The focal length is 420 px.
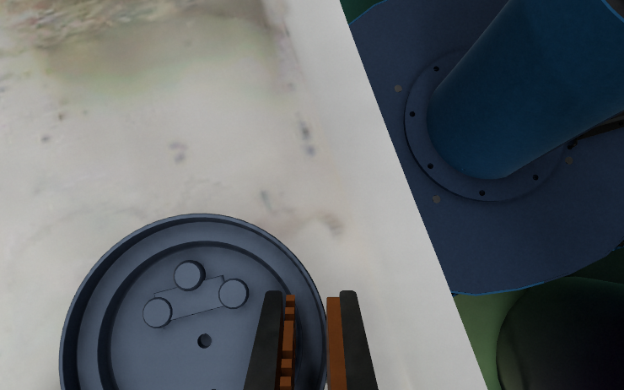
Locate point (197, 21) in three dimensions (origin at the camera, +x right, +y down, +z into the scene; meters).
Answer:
(-0.049, -0.075, 0.183)

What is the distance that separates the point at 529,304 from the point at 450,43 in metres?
0.530

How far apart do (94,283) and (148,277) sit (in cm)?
1.3

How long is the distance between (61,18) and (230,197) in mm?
109

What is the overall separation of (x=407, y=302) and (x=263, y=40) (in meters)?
0.123

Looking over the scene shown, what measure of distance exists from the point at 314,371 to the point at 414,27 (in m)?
0.697

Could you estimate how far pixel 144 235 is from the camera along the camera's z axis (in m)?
0.109

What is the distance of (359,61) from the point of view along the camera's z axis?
0.589 feet

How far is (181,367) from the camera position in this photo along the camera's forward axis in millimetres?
109

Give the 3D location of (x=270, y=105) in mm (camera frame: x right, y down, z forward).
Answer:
(-17, -37, 176)

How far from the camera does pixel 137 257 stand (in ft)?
0.359

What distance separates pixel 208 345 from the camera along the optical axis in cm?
11.2

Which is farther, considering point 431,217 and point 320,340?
point 431,217

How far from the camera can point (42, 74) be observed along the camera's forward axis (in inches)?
7.01

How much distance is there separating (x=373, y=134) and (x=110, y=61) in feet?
0.378

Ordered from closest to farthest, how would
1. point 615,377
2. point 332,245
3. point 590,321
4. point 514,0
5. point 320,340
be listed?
1. point 320,340
2. point 332,245
3. point 514,0
4. point 615,377
5. point 590,321

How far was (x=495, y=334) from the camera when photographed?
88.2 centimetres

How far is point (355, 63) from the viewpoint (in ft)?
0.588

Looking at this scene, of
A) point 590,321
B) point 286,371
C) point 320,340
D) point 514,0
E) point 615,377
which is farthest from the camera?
point 590,321

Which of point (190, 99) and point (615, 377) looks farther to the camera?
point (615, 377)

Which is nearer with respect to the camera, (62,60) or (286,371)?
(286,371)

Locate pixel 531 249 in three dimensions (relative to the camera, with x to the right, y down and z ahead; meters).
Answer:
(0.330, 0.082, 0.639)

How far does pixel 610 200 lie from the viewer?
0.652 metres
